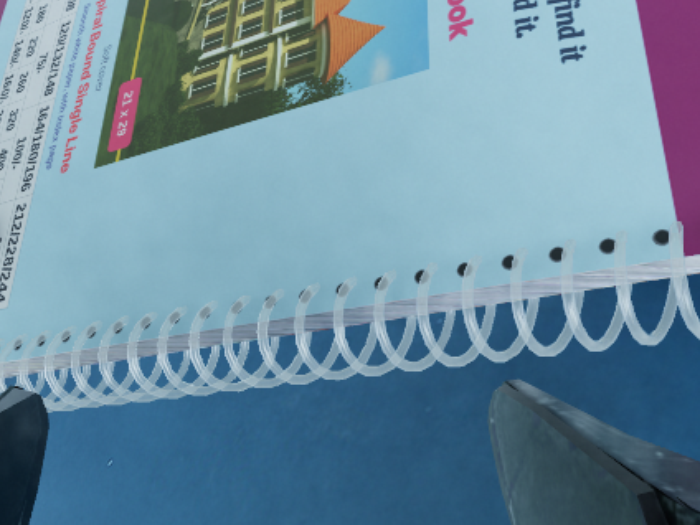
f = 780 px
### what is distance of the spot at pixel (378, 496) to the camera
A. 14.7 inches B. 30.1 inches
A. 14.7 inches

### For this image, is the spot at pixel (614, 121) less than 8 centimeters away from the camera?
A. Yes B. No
B. No

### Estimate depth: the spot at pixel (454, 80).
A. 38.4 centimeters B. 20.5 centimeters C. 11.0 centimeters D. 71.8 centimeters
B. 20.5 centimeters

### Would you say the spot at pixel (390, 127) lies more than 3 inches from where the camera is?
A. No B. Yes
B. Yes

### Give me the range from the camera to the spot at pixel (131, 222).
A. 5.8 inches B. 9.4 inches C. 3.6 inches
B. 9.4 inches

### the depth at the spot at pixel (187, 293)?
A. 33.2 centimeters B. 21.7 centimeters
B. 21.7 centimeters

